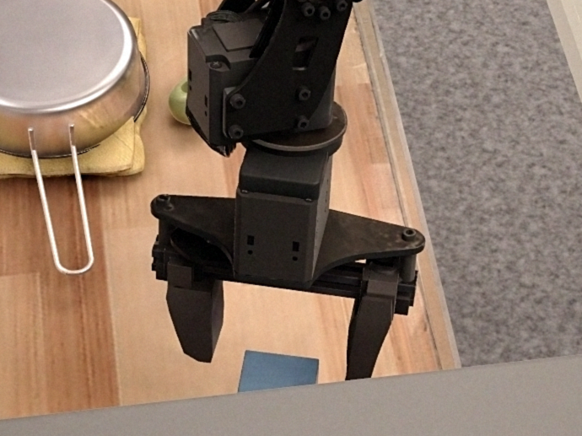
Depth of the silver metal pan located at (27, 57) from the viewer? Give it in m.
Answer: Approx. 0.833 m.
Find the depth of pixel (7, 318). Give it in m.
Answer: Approx. 0.784 m.
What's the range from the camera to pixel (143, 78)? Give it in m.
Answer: Approx. 0.862 m.
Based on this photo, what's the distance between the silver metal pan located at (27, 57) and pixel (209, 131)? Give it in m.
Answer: Approx. 0.258 m.
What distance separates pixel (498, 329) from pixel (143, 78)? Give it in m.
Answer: Approx. 0.725 m.
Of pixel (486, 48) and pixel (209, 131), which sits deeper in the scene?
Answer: Pixel (486, 48).
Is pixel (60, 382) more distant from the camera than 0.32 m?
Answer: Yes.
